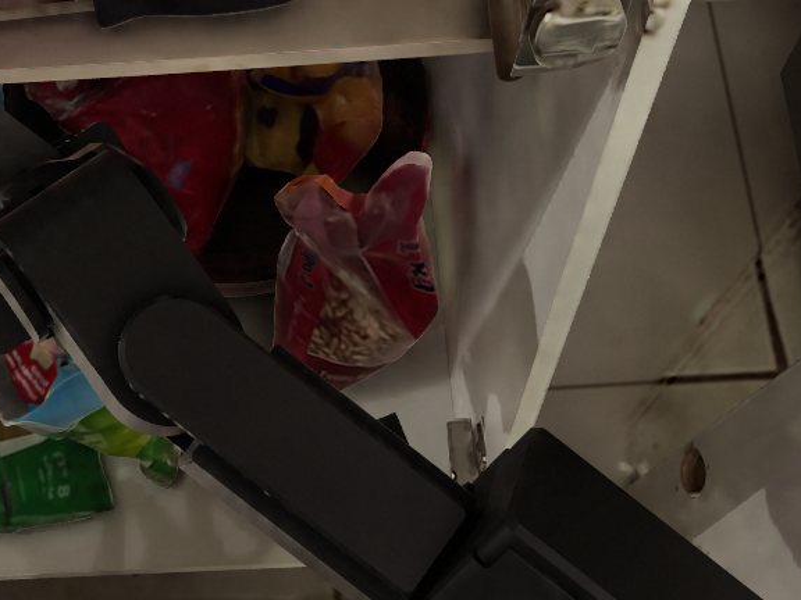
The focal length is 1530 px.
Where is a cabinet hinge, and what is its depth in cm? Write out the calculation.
Position in the image: (552, 28)
Endpoints: (520, 38), (623, 38)
Size in the image = 623 - 520 = 103 px
Physical size ≈ 3.4 cm
Depth = focal length * physical size / size in the image = 1530 * 3.4 / 103 = 50.5 cm
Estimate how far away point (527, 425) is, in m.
0.83
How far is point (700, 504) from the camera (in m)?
1.11
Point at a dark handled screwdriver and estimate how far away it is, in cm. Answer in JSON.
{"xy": [124, 9], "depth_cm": 77.4}
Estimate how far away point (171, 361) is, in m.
0.58
